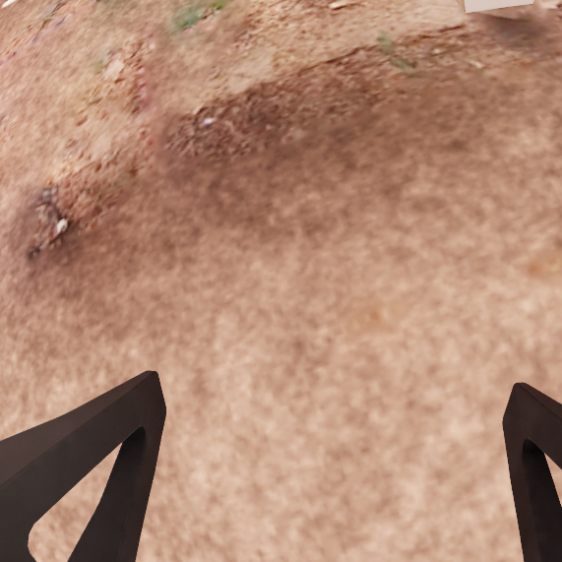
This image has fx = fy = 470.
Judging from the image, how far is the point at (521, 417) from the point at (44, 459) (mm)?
Approx. 100 millimeters.
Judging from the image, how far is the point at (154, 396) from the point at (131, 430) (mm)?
Approx. 15 millimeters.
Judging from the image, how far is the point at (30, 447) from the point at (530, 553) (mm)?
Approx. 105 millimeters.
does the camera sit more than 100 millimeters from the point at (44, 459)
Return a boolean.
False
